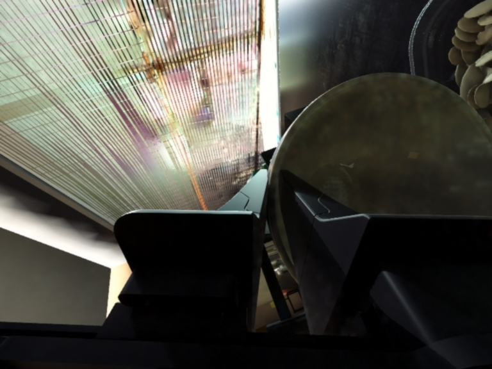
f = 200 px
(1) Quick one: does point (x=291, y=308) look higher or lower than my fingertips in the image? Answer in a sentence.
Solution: In the image, point (x=291, y=308) appears lower than the fingertips.
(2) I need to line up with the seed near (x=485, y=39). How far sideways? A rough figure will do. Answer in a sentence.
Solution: The arm's lateral step to align the jaws with the seed near (x=485, y=39) is 13 cm right.
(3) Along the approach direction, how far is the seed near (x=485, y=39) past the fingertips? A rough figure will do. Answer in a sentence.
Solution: Along where the gripper points, the separation between its tips and the seed near (x=485, y=39) is 6 cm.
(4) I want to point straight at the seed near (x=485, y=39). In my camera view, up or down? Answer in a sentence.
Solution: Pointing the TCP at the seed near (x=485, y=39) means moving it in the image up.
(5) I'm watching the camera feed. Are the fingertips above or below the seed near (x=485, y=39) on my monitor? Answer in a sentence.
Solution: The fingertips appear below the seed near (x=485, y=39) in the photo.
